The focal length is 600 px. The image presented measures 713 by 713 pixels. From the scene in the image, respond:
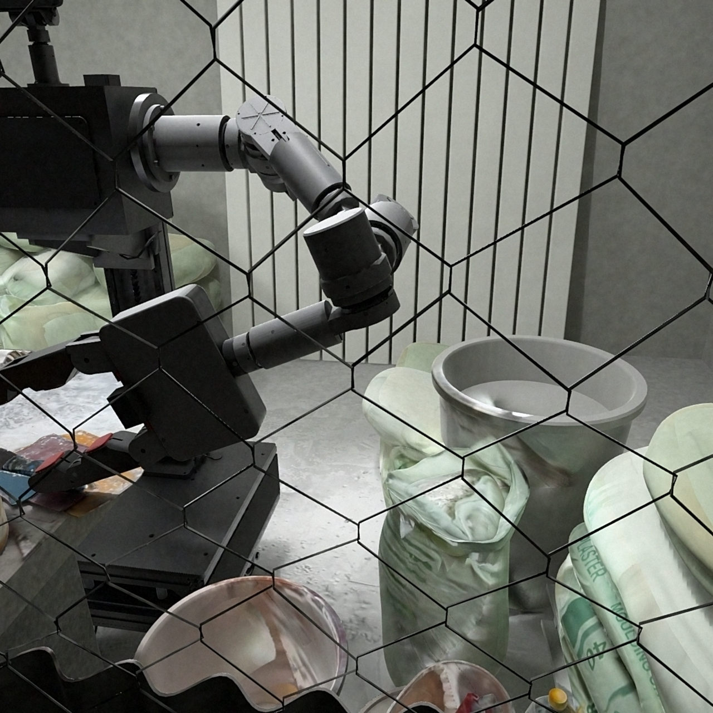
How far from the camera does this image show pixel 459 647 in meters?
1.229

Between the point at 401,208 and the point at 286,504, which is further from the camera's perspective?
the point at 286,504

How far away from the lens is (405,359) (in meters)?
2.463

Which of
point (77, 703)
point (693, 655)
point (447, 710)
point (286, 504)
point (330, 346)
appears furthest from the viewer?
point (286, 504)

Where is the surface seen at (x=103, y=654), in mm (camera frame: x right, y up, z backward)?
(-647, -763, -1527)

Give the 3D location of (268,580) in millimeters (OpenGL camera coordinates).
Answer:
(-128, -328, -873)

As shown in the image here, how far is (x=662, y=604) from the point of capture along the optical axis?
0.899 m

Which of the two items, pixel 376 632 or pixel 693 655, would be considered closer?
pixel 693 655

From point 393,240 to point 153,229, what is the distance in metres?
0.794

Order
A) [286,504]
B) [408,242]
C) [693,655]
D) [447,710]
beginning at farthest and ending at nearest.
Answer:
[286,504] > [447,710] > [693,655] > [408,242]

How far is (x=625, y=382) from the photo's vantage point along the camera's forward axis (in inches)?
60.56

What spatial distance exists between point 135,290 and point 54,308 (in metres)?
1.070

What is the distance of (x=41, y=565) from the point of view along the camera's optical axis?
66.9 cm

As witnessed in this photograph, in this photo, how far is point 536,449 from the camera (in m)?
1.356

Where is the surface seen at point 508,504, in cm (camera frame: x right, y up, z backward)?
(33.9, -32.9, -132.5)

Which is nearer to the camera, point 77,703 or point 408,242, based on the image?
point 77,703

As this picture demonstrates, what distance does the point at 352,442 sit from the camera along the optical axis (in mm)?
2460

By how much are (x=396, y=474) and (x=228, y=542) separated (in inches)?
16.08

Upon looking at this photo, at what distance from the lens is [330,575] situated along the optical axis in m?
1.769

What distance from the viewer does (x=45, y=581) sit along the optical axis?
678mm

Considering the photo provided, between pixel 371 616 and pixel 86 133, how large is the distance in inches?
53.02

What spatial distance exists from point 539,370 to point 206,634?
123.8 cm

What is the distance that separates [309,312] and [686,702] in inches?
28.41
